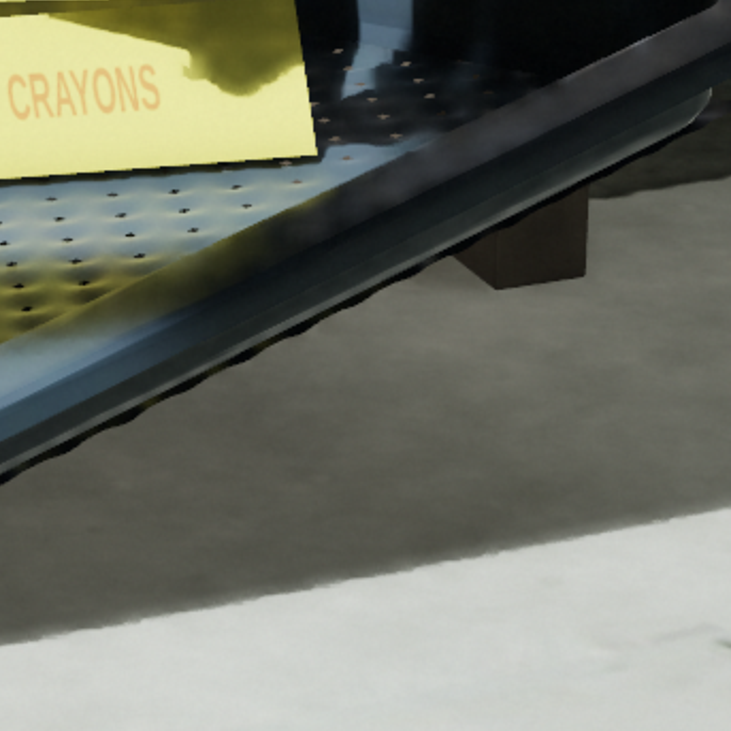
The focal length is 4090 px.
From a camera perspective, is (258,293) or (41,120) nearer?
(258,293)

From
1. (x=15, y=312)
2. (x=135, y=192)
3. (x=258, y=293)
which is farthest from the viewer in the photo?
(x=135, y=192)

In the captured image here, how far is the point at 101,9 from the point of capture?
670 mm

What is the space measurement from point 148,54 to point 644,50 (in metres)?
0.083

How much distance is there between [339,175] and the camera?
67.5 cm

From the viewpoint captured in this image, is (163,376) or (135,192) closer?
(163,376)

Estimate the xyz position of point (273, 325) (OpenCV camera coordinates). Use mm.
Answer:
(-14, -6, 606)

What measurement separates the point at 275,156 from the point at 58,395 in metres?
0.142

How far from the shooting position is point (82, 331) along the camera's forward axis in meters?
0.559

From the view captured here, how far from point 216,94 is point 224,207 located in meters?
0.022

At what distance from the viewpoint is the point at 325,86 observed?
72.0cm

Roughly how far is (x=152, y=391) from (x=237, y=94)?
10.0 cm

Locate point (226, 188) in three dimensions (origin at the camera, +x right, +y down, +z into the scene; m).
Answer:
(-0.023, -0.029, 0.675)

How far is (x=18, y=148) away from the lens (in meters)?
0.679

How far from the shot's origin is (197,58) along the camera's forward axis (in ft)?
2.209

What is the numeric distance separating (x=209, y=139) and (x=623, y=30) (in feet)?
0.257

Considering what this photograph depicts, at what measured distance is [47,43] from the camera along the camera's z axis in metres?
0.672

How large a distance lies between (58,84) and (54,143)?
0.010m

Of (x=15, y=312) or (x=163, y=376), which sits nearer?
(x=163, y=376)

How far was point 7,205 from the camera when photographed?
67.4 centimetres

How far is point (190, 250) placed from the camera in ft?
2.127

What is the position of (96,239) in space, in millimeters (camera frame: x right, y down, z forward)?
(-43, -20, 655)

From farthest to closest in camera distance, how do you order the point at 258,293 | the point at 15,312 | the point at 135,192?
the point at 135,192, the point at 15,312, the point at 258,293
